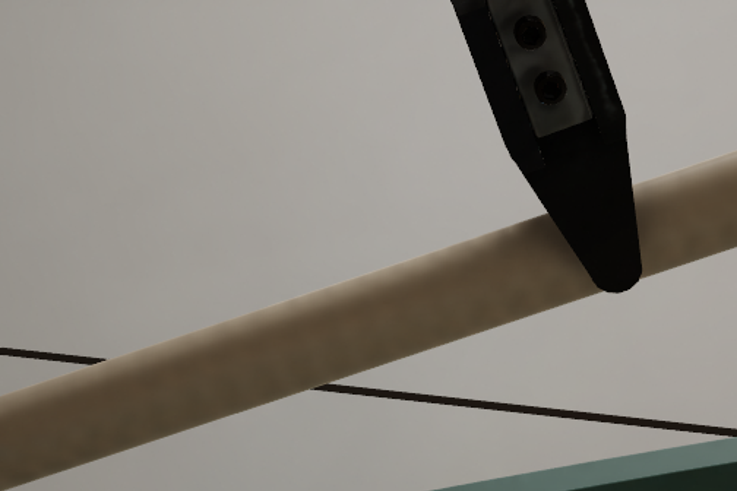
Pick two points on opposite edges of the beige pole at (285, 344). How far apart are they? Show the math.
Actual size ≈ 1.6 cm
Opposite edges: (272, 304), (301, 391)
Size in the image = √((301 − 272)² + (391 − 304)²) = 92 px
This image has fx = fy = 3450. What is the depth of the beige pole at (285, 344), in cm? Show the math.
Depth = focal length × actual size / size in the image = 3450 × 1.6 / 92 = 60.0 cm
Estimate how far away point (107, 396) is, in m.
0.586
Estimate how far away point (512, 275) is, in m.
0.583
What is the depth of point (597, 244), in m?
0.579
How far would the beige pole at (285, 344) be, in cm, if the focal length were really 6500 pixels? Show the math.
Depth = focal length × actual size / size in the image = 6500 × 1.6 / 92 = 113.0 cm
